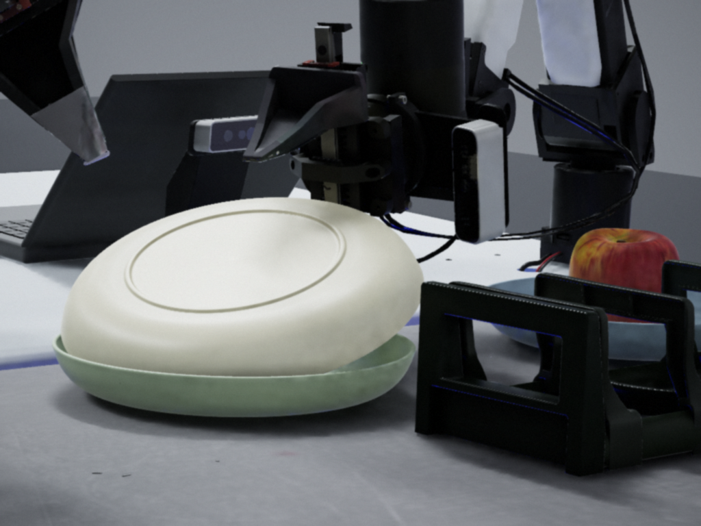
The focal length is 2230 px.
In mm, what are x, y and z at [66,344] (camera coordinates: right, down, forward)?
(-150, 43, 1175)

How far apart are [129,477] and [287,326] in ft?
0.483

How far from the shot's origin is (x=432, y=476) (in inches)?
40.23

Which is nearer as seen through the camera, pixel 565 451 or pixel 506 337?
pixel 565 451

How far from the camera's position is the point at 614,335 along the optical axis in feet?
4.219

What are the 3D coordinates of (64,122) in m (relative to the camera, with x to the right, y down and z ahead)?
(-0.133, -0.065, 1.036)

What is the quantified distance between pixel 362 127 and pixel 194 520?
0.394 m

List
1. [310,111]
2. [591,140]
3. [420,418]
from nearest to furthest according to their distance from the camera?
[420,418] < [310,111] < [591,140]

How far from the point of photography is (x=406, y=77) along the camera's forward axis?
51.93 inches

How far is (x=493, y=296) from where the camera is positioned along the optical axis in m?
1.060

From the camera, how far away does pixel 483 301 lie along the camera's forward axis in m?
1.065

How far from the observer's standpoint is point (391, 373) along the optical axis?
114.8cm

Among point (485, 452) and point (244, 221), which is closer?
point (485, 452)

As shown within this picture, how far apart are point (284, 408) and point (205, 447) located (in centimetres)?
6.1

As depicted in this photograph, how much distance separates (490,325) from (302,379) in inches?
13.64

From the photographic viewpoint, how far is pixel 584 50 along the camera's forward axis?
1.603 m

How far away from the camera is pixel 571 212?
1677mm
